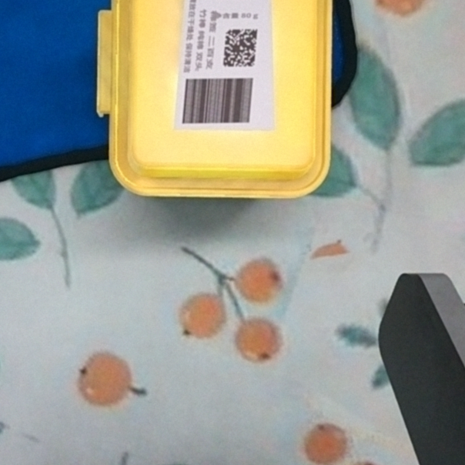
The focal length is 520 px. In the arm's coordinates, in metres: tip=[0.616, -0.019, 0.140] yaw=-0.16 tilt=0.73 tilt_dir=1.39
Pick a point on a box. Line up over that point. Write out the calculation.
Box: at (203, 47)
Where the gripper would land: (168, 262)
Gap right in the picture ≈ 0.011 m
Gap up in the picture ≈ 0.071 m
Picture right, in the arm's axes = (cos(yaw), sin(yaw)) = (cos(-0.16), sin(-0.16)) = (0.987, -0.159)
Picture up, in the arm's axes = (-sin(yaw), cos(yaw)) = (0.159, 0.987)
Move = gap right × picture right + gap up × picture up = 0.011 × (0.987, -0.159) + 0.071 × (0.159, 0.987) = (0.022, 0.068) m
New position = tip + move = (0.616, -0.019) + (0.022, 0.068) = (0.638, 0.049) m
Distance to move = √(0.022² + 0.068²) = 0.071 m
Lined up to begin with (within 0.02 m)? 0.071 ≥ 0.02, so no
